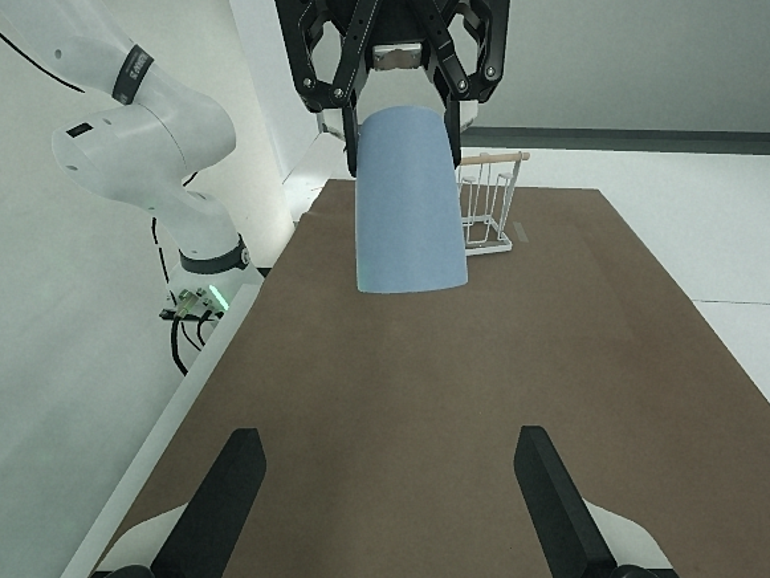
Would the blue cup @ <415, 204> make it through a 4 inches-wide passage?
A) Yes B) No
A
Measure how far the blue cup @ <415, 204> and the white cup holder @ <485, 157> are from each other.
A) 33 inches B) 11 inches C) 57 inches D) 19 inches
D
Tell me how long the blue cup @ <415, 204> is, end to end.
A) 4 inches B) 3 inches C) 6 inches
A
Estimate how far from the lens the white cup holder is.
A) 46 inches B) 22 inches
B
